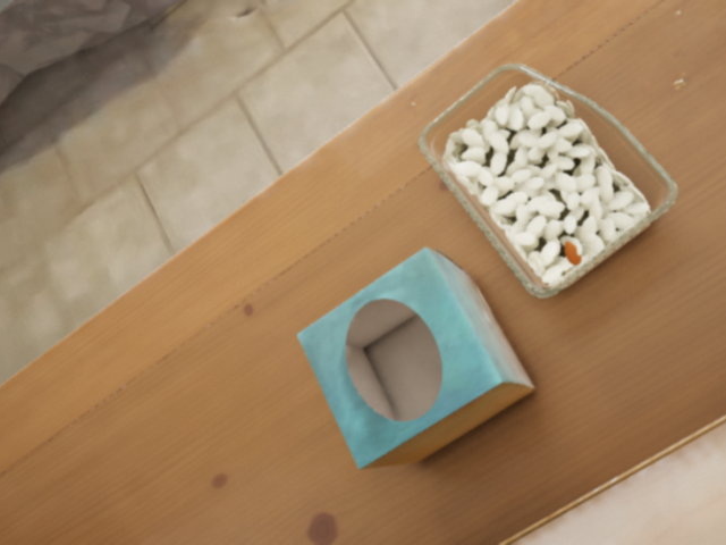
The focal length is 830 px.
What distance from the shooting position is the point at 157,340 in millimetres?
808

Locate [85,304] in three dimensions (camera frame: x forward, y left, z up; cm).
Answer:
(195.3, 65.4, -7.6)

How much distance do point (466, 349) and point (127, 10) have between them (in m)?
1.77

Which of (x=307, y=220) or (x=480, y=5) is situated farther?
(x=480, y=5)

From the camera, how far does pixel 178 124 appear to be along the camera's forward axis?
77.26 inches

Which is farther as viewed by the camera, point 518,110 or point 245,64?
point 245,64

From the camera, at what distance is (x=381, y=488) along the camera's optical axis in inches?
27.29

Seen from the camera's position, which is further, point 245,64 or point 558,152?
point 245,64

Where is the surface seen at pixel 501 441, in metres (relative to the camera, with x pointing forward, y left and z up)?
(0.664, -0.111, -0.135)

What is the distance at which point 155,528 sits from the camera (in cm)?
76.5

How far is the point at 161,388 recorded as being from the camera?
0.79 meters

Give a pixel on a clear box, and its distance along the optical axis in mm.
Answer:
(475, 102), 665 mm

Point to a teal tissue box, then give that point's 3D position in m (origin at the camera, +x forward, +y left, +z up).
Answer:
(405,378), at (0.703, -0.036, -0.090)

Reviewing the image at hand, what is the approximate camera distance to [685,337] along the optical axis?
62.9 cm

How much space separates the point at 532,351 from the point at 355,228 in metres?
0.20

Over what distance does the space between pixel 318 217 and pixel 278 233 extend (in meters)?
0.04

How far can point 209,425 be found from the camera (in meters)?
0.77

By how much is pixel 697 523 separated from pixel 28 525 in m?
0.77

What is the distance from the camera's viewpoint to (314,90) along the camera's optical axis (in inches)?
72.44
